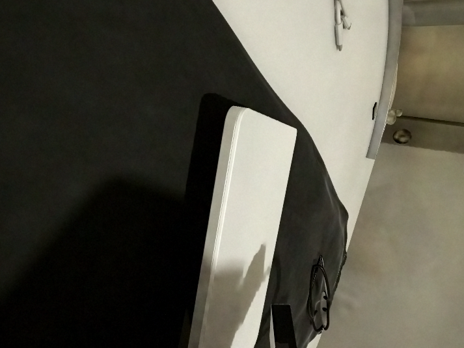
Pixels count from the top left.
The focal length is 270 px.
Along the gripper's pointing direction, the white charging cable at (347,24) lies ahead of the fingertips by 24.9 cm.
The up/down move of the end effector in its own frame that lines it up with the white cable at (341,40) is 10.2 cm up.
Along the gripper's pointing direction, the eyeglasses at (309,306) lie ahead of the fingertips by 17.1 cm.
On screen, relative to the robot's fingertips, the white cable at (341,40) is higher.
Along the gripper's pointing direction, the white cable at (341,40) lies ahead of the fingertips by 23.6 cm.
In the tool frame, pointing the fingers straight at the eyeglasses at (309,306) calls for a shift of 8.6 cm to the right and 21.6 cm down.
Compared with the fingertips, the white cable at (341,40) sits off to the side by 10.3 cm to the right.
